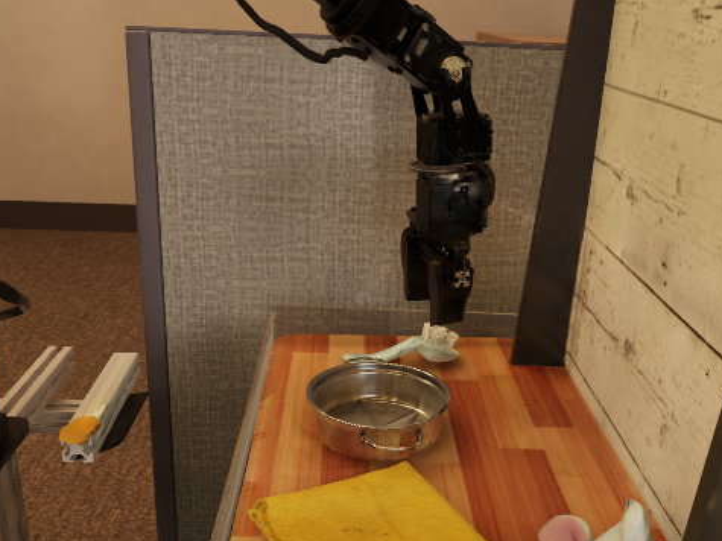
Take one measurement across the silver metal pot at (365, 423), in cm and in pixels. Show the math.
Actual span ≈ 9.2 cm
Edges: (305, 392), (440, 426)
Apparent span = √((440 − 305)² + (426 − 392)²) = 139 px
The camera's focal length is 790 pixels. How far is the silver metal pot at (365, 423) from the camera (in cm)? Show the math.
Depth = focal length × actual span ÷ apparent span = 790 × 9.2 ÷ 139 = 52.3 cm
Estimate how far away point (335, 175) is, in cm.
68.3
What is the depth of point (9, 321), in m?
2.03
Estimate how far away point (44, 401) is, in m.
0.59
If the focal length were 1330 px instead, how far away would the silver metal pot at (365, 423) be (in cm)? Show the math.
Depth = focal length × actual span ÷ apparent span = 1330 × 9.2 ÷ 139 = 88.0 cm
